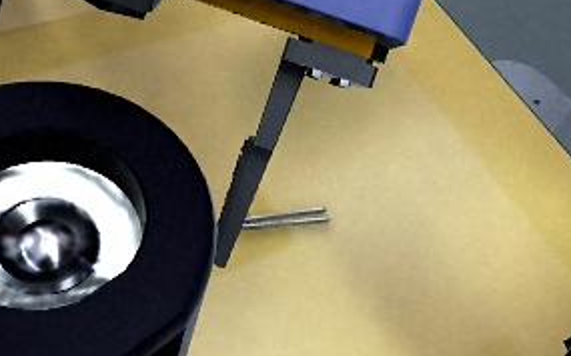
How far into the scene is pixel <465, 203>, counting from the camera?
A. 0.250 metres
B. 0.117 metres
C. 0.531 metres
C. 0.531 metres
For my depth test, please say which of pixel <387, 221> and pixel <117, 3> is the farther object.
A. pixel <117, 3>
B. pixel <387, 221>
B. pixel <387, 221>
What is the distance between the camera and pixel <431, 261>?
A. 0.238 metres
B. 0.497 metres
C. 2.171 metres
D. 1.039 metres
B. 0.497 metres
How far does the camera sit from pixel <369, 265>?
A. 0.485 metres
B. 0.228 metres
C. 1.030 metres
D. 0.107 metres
A. 0.485 metres
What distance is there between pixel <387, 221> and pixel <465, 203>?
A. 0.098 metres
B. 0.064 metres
B. 0.064 metres
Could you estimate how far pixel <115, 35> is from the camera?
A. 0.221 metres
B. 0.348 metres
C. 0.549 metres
C. 0.549 metres
